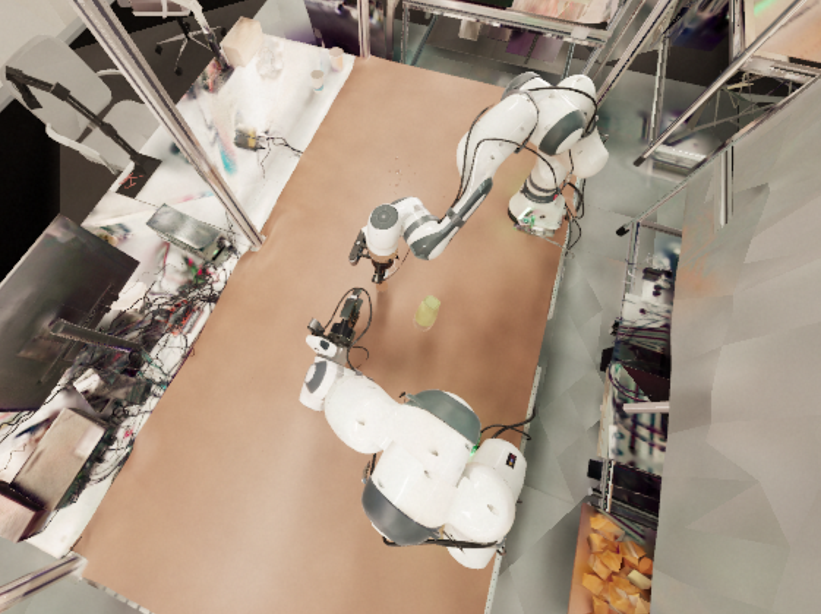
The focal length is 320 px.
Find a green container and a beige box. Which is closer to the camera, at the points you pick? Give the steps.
Green container: at (423, 323), depth: about 109.1 cm
Beige box: at (239, 43), depth: about 164.8 cm
Depths: 109.1 < 164.8
Closer to the camera: green container
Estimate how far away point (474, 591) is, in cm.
92.9
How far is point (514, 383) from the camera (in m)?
1.126
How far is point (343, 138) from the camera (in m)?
1.525
